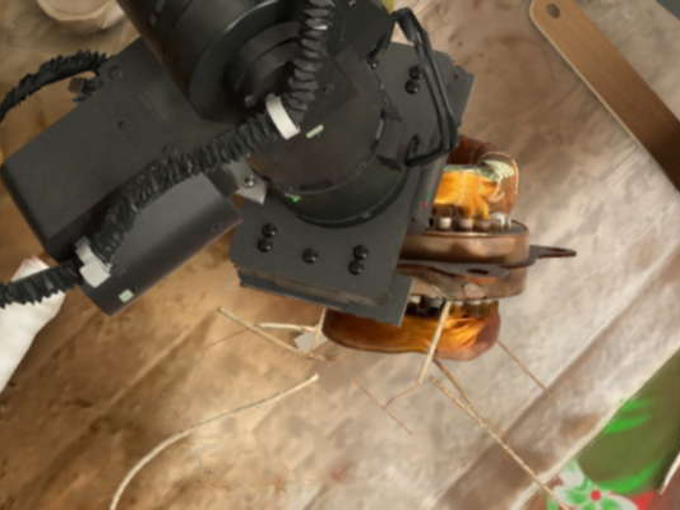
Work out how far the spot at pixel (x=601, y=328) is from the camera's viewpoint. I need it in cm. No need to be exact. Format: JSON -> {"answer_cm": 101}
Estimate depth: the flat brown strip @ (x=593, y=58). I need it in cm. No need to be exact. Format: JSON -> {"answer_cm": 105}
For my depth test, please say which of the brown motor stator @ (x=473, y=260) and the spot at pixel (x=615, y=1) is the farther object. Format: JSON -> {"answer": "spot at pixel (x=615, y=1)"}
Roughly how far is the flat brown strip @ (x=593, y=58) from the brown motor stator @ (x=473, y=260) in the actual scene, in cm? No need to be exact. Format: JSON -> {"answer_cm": 19}
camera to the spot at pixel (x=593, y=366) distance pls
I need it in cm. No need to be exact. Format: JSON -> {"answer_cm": 100}
